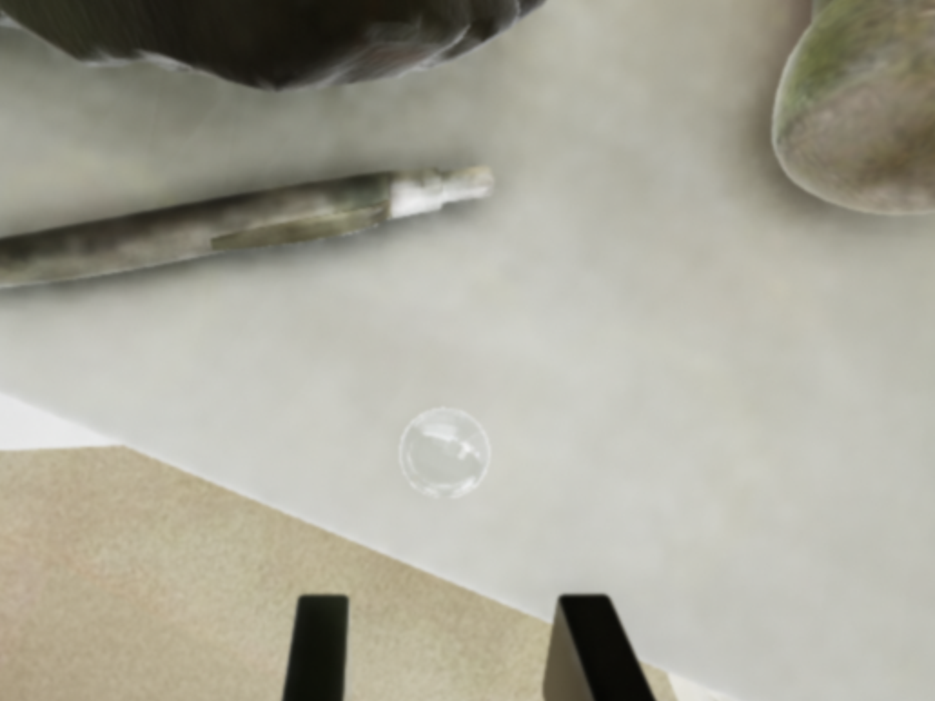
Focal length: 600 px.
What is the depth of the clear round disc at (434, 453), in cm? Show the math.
Actual size ≈ 1.9 cm
Endpoints: (399, 453), (490, 453)
Size in pixels = 490 − 399 = 91 px
Depth = focal length × actual size ÷ size in pixels = 600 × 1.9 ÷ 91 = 12.5 cm
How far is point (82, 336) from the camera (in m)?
0.133
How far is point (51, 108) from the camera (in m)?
0.136
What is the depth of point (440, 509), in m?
0.132
